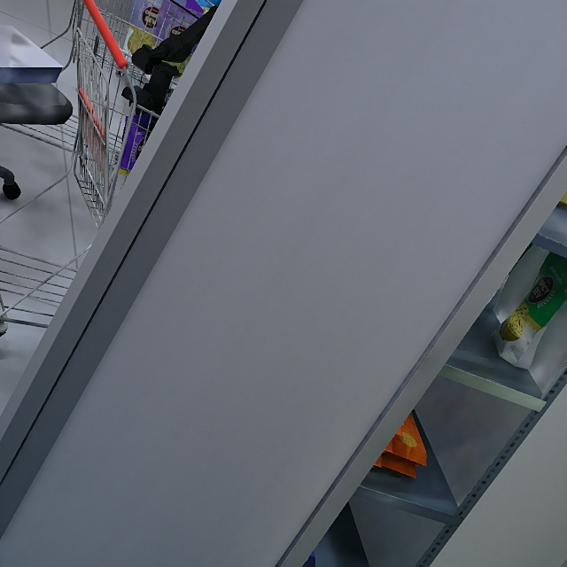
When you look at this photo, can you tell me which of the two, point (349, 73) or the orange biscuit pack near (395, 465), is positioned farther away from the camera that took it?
orange biscuit pack near (395, 465)

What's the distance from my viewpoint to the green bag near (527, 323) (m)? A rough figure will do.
3.1

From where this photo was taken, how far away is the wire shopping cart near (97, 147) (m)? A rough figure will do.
3.5

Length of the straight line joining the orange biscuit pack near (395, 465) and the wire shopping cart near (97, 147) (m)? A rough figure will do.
1.2

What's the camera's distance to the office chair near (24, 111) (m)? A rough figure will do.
3.9

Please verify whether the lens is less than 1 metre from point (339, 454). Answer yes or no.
no

